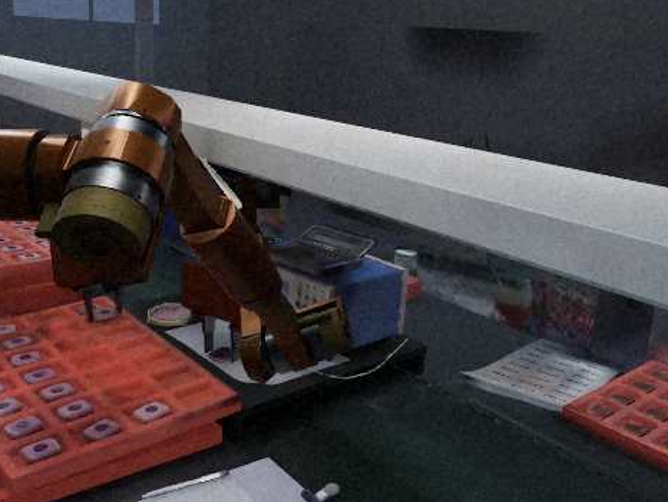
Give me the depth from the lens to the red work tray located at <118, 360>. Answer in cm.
The camera is 124.1 cm from the red work tray located at <118, 360>.
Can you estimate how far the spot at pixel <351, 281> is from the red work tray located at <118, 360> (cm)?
41.1 cm or so.
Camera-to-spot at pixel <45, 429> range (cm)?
Estimated at 106.6 cm.
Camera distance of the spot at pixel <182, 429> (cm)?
Roughly 108.8 cm.
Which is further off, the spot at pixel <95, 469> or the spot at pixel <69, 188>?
The spot at pixel <95, 469>, by depth.
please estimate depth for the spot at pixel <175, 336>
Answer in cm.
Approximately 140.2 cm.
